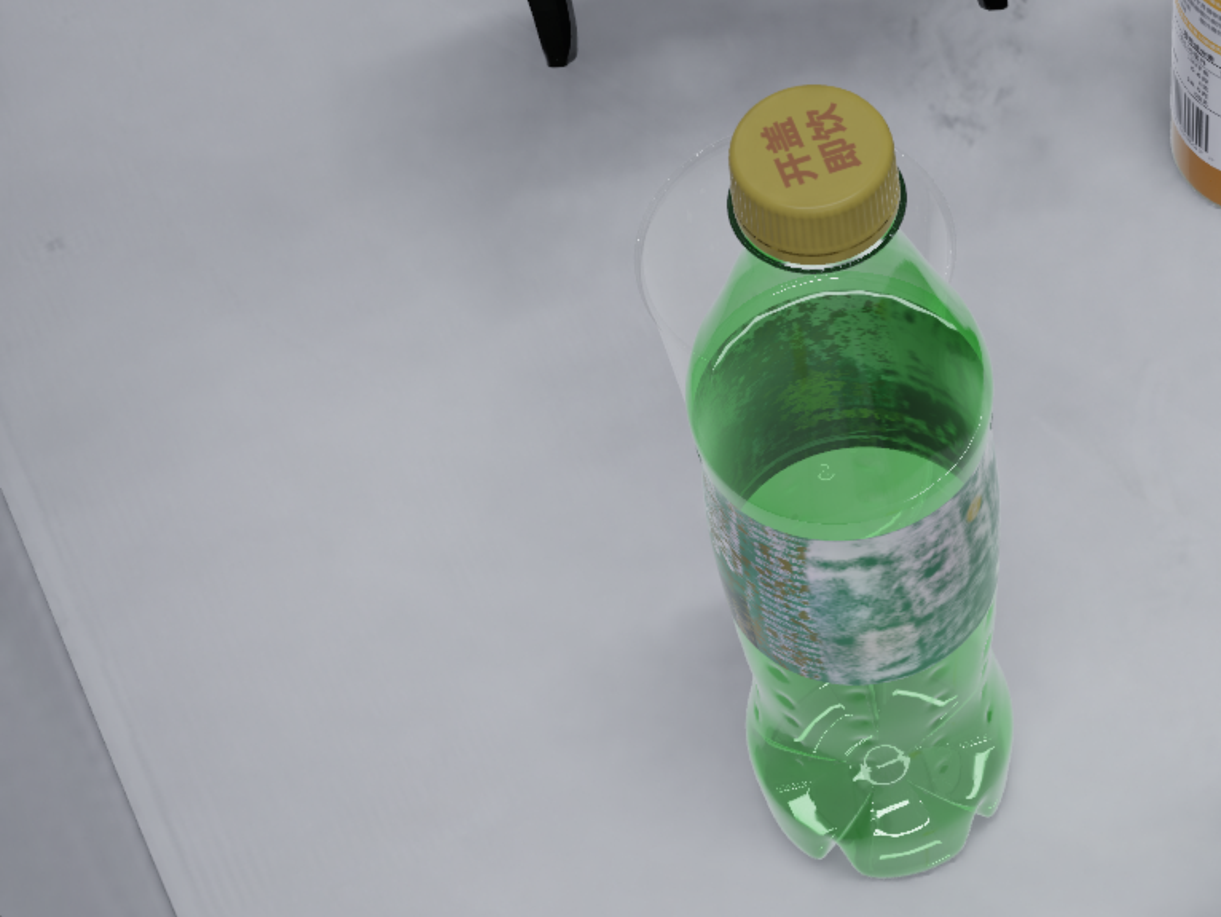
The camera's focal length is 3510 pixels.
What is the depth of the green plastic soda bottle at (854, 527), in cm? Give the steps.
Real size: about 6.0 cm
Edge pixels: (712, 545), (1000, 509)
Apparent size = sqrt((1000 - 712)^2 + (545 - 509)^2) = 290 px
Distance = focal length * real size / apparent size = 3510 * 6.0 / 290 = 72.6 cm
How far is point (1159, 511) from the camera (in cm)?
88.1
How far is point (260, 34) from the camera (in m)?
0.963
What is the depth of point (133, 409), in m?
0.903
